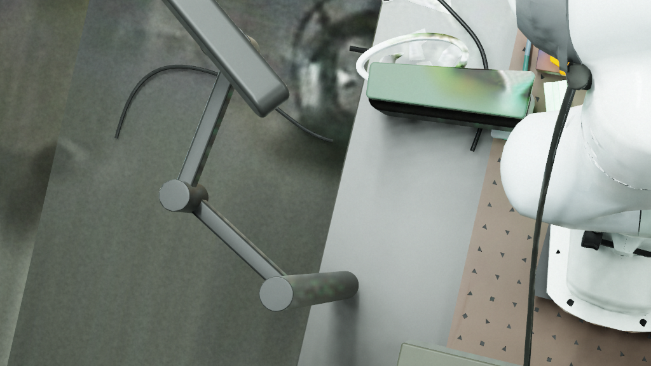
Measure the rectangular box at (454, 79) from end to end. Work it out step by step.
Real size ≈ 19.3 cm
Endpoints: (356, 66), (532, 90)
Size in pixels = √((532 - 356)² + (90 - 66)²) = 178 px
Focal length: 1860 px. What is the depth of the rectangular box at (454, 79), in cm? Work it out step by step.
Distance from the camera = focal length · real size / size in pixels = 1860 · 19.3 / 178 = 201.7 cm
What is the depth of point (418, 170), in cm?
210.2
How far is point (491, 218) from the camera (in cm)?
207.5
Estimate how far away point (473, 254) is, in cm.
207.7
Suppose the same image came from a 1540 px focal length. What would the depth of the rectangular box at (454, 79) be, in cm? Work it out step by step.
Distance from the camera = focal length · real size / size in pixels = 1540 · 19.3 / 178 = 167.0 cm
